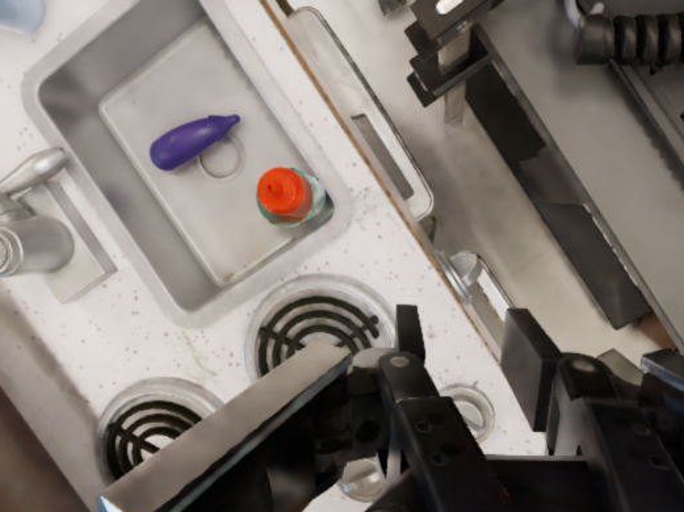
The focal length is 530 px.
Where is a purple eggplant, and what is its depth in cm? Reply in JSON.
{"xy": [181, 143], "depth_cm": 46.2}
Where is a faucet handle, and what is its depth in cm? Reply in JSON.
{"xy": [28, 172], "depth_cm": 40.0}
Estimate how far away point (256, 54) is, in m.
0.405
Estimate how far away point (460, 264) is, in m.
0.463
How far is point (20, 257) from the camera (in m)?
0.376
